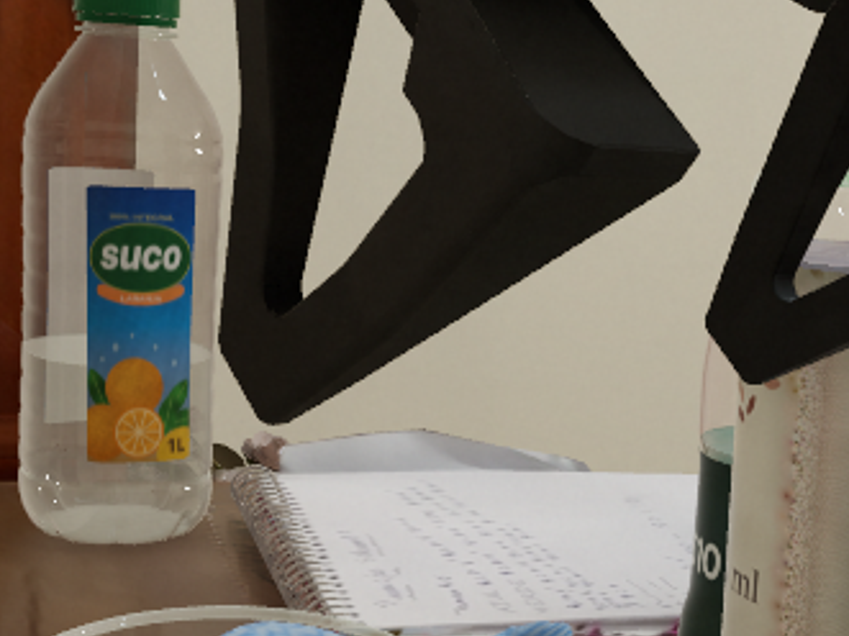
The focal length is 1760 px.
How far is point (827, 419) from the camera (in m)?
0.331
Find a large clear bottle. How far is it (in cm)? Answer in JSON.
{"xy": [114, 457], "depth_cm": 73.1}
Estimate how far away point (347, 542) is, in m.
0.696
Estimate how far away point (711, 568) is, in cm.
55.9
